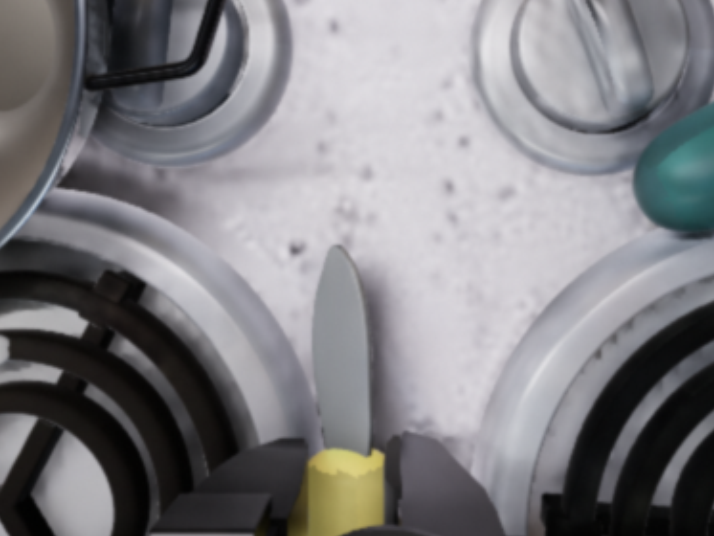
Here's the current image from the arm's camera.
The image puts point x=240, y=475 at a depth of 12.0 centimetres.
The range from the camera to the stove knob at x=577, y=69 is 13.4 centimetres.
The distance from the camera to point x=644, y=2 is 13.2 centimetres.
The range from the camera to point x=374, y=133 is 15.0 centimetres.
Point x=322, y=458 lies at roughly 13.7 centimetres from the camera.
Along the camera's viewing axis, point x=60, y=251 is 15.1 centimetres out.
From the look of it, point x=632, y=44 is 12.4 centimetres from the camera.
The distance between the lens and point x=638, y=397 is 13.3 centimetres.
